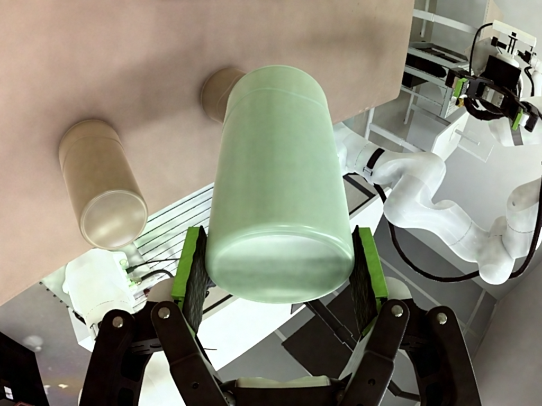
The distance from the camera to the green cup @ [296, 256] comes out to 10.8 cm.
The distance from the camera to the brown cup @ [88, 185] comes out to 19.5 cm.
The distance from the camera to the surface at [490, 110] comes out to 31.7 cm.
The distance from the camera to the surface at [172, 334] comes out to 8.2 cm.
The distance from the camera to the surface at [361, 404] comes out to 6.2 cm.
